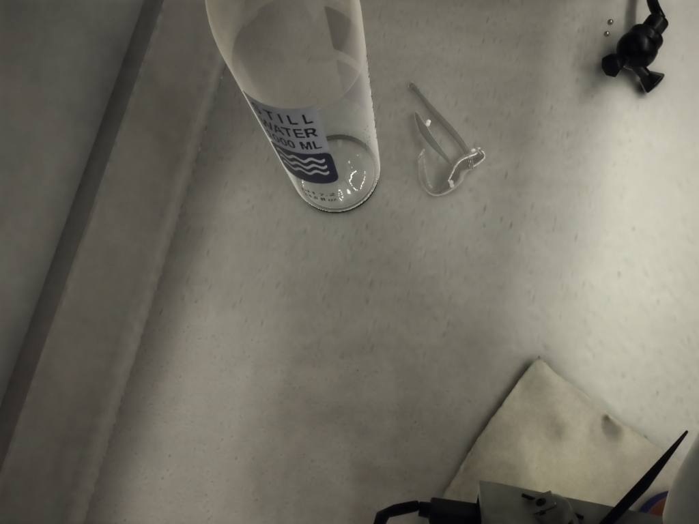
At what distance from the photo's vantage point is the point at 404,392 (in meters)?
0.434

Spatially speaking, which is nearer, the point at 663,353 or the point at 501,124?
the point at 663,353

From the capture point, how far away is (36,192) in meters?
0.353

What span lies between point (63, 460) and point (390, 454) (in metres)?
0.250

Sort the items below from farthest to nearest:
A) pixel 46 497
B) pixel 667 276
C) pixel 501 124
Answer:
pixel 501 124 > pixel 667 276 > pixel 46 497

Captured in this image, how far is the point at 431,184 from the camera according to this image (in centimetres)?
47.1

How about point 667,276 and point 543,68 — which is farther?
point 543,68

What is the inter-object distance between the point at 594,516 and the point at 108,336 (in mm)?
366

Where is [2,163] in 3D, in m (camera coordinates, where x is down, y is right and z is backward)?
(-0.059, -0.206, -0.322)

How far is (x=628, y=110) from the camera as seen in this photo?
0.468m

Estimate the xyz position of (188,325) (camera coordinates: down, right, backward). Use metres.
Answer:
(0.055, -0.138, -0.465)

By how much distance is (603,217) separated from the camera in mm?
449

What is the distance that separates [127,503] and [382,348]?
0.240m

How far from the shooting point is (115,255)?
42.5 centimetres

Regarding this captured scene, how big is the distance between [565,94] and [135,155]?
0.368 m

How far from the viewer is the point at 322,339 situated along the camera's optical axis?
45.0 cm

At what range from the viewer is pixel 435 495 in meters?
0.414
